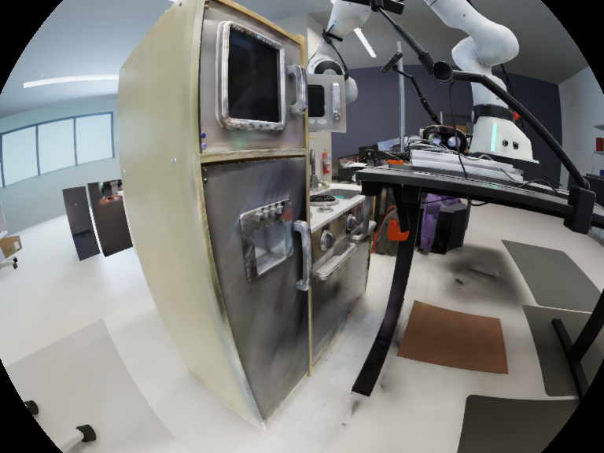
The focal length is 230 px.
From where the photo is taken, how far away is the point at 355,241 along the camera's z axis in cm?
82.8

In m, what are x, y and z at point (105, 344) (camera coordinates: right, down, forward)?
(-0.945, 0.570, 0.694)

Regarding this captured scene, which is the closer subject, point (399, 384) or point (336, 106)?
point (336, 106)

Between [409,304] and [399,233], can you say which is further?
[409,304]

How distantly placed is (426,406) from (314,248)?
666 millimetres

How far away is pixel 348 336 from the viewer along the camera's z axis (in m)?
0.883

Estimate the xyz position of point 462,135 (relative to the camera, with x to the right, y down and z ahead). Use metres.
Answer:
(0.557, -0.316, 0.609)

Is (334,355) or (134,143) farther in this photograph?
(334,355)

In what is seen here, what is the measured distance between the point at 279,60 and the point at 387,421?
96.6 cm

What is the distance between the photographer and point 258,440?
0.447 metres

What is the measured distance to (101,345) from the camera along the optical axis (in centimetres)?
68.0

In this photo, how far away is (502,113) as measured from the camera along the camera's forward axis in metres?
0.374

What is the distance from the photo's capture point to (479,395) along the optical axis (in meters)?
0.468

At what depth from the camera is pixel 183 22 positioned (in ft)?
0.630

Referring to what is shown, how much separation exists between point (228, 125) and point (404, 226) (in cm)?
46.7

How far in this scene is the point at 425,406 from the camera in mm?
506

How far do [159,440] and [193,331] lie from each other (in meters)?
0.477
